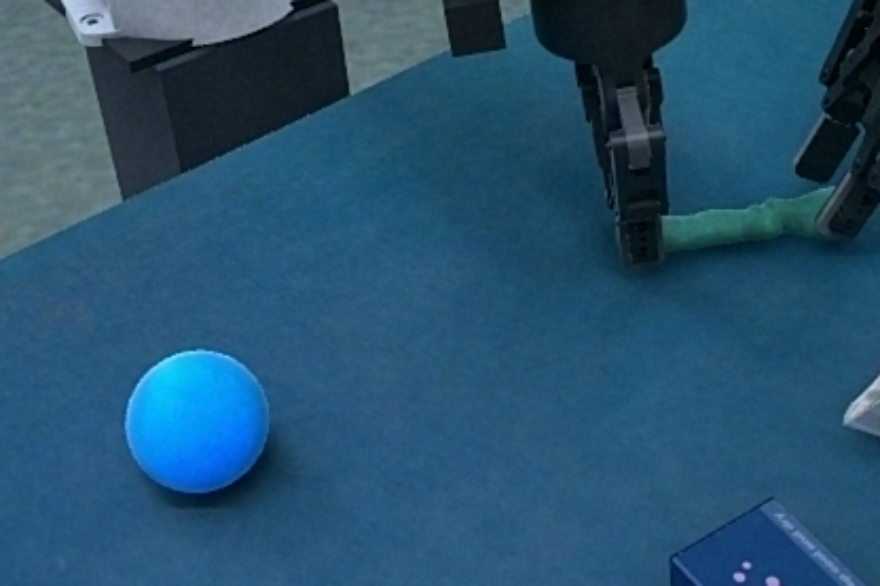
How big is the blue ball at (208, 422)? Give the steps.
Real span ≈ 6.1 cm
Endpoints: (126, 422), (268, 422)
Span in the image = 268 - 126 = 142 px
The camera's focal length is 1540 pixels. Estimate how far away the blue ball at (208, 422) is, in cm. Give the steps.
Depth = focal length * real span / span in the image = 1540 * 6.1 / 142 = 66.2 cm
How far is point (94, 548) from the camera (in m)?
0.662
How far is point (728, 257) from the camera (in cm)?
81.2
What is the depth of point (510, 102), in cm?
96.1
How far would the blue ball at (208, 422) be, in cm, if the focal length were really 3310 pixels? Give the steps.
Depth = focal length * real span / span in the image = 3310 * 6.1 / 142 = 142.2 cm
